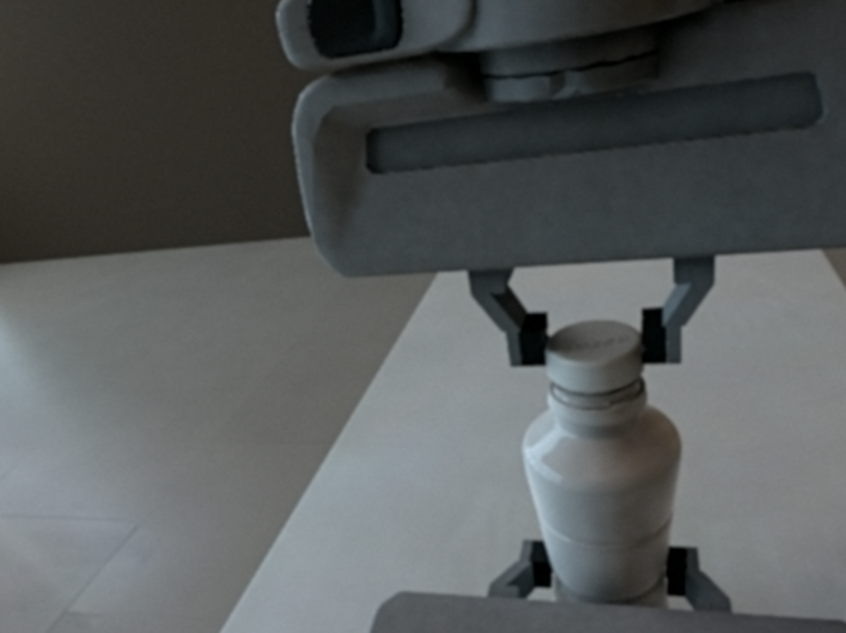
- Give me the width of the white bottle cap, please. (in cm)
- approx. 3.6cm
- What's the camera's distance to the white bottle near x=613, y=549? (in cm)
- approx. 29.1cm
